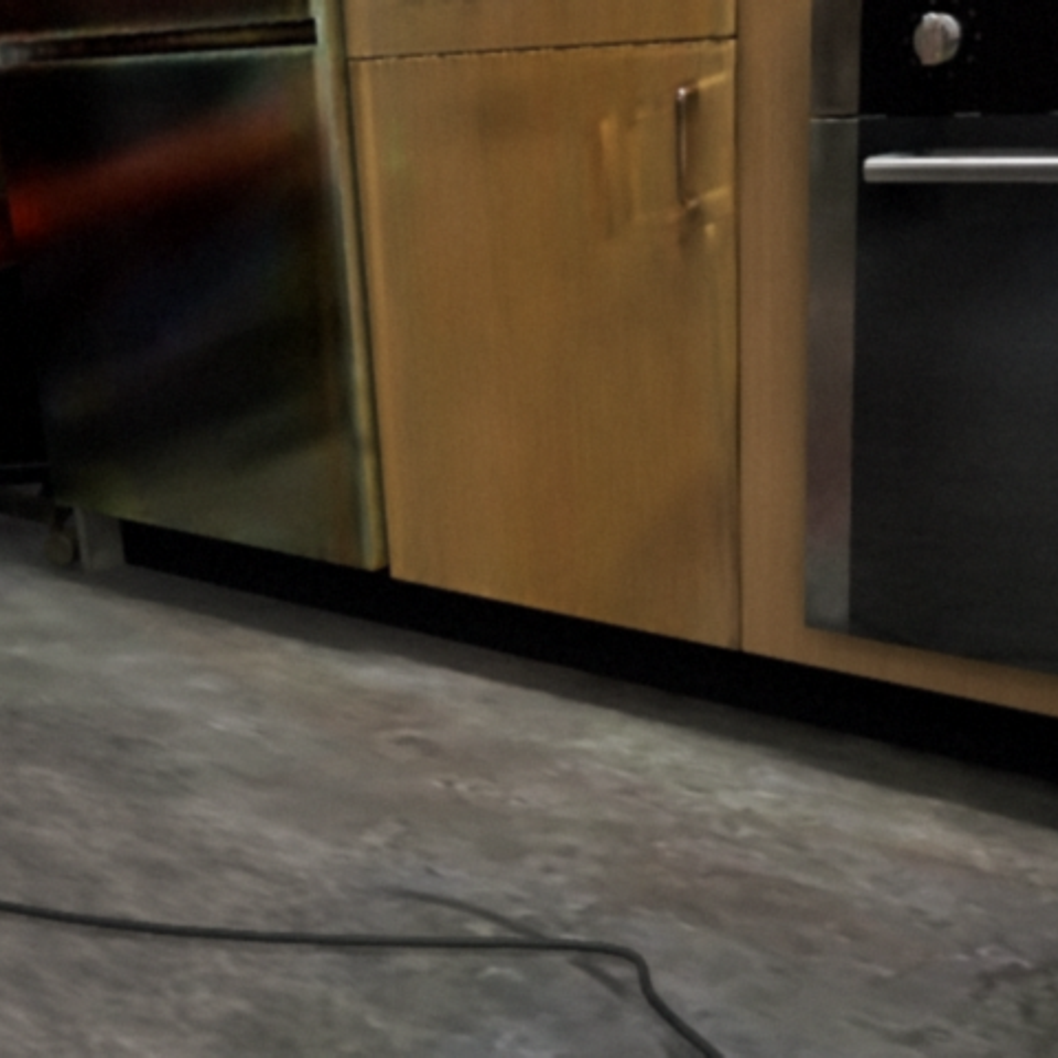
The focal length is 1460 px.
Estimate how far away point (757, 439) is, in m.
1.390
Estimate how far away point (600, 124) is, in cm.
139.3
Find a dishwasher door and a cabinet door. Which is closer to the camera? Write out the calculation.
Dishwasher door: pixel (261, 362), depth ≈ 172.4 cm
Cabinet door: pixel (611, 479), depth ≈ 150.0 cm
Compare the depths: 150.0 < 172.4
Closer to the camera: cabinet door
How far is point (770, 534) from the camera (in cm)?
141.0
